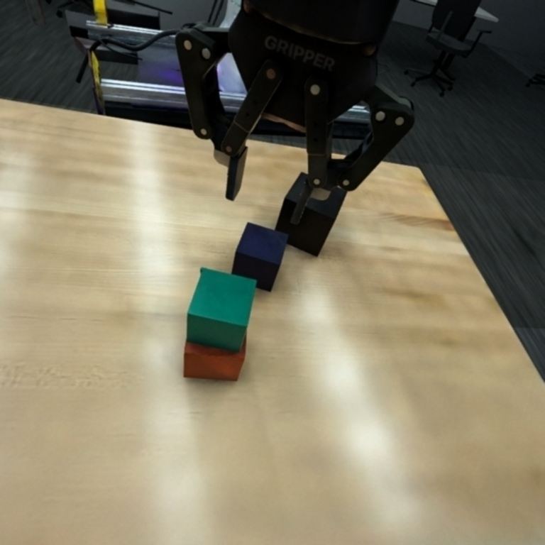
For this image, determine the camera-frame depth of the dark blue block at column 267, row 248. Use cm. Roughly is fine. 35 centimetres.
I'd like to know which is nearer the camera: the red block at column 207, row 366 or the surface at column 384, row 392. The red block at column 207, row 366.
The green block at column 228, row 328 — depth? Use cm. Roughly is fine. 24 centimetres.
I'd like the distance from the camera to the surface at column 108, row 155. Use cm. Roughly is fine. 47 centimetres.
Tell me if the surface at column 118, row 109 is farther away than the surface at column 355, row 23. Yes.
